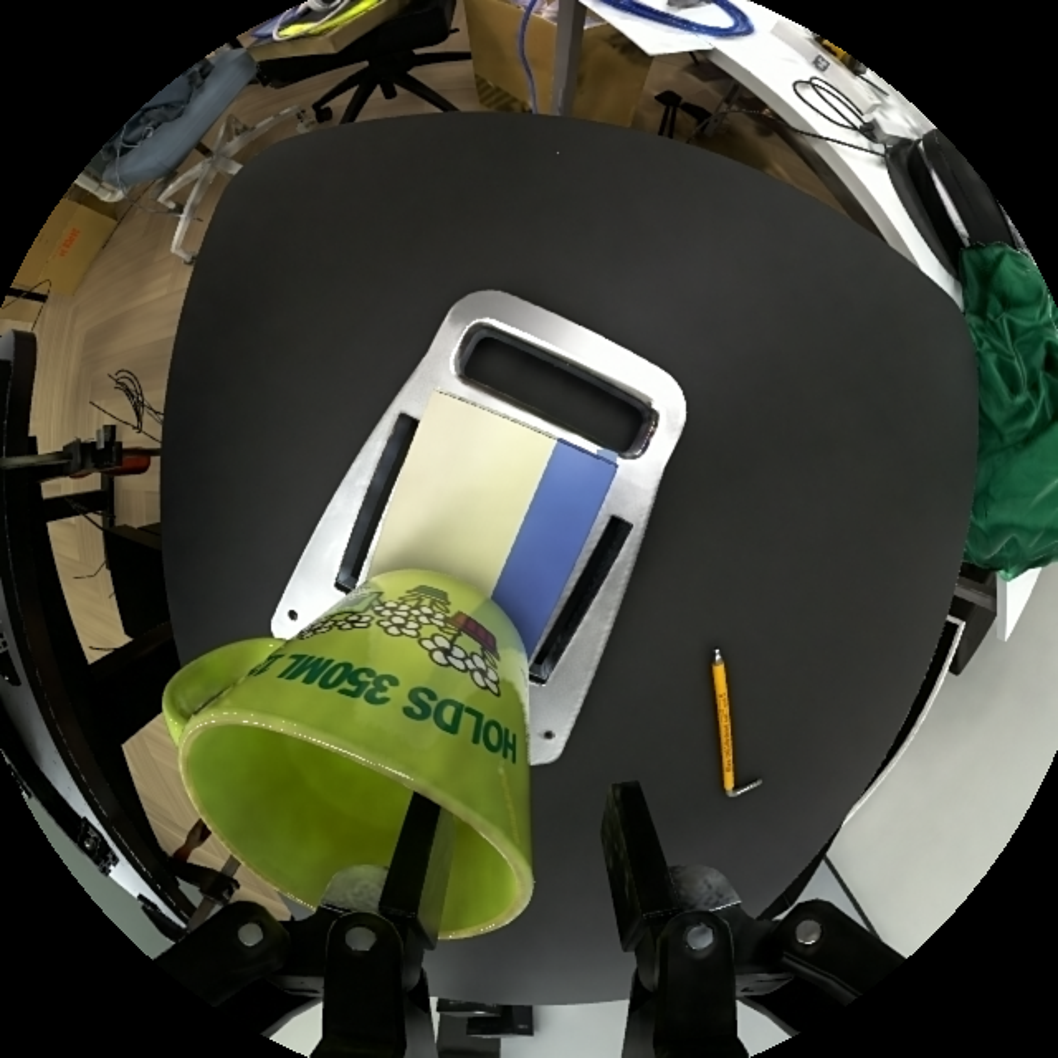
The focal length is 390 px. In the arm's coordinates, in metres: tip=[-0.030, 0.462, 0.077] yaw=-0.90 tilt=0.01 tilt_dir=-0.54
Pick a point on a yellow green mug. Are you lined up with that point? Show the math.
Yellow green mug: at (323, 804)
Going straight down, the gripper lands at: (528, 675)
Offset right in the image ≈ -0.069 m
Offset up in the image ≈ -0.029 m
Image right, in the arm's axes = (cos(yaw), sin(yaw)) = (cos(-0.90), sin(-0.90)) = (0.622, -0.783)
Image up, in the arm's axes = (-sin(yaw), cos(yaw)) = (0.783, 0.622)
Move = offset right · image right + offset up · image up = -0.069 · (0.622, -0.783) + (-0.029) · (0.783, 0.622) = (-0.066, 0.036) m
New position = tip + move = (-0.030, 0.462) + (-0.066, 0.036) = (-0.096, 0.498) m
Distance to move = √((-0.066)² + 0.036²) = 0.075 m
Lined up (within 0.02 m)? 0.075 ≥ 0.02, so no
